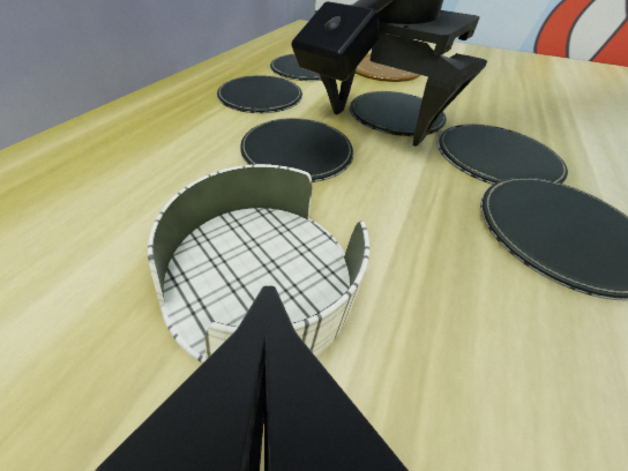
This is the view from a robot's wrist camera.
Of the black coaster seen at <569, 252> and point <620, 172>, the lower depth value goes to the black coaster seen at <569, 252>.
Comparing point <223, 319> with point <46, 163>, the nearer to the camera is point <223, 319>.
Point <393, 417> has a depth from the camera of 6 inches.
